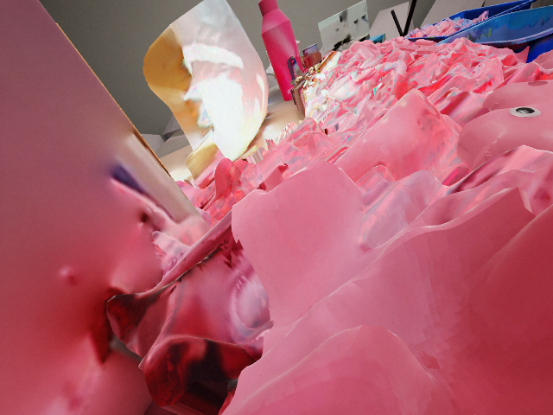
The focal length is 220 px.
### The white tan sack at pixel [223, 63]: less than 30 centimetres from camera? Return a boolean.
false

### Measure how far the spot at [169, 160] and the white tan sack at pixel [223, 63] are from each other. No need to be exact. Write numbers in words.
fifty-eight centimetres

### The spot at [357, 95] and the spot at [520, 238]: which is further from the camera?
the spot at [357, 95]

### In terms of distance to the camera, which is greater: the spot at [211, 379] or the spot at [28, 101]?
the spot at [28, 101]

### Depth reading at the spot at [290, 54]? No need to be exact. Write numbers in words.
ninety-two centimetres

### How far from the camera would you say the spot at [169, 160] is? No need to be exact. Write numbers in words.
one hundred two centimetres

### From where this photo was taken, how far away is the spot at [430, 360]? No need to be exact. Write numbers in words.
ten centimetres

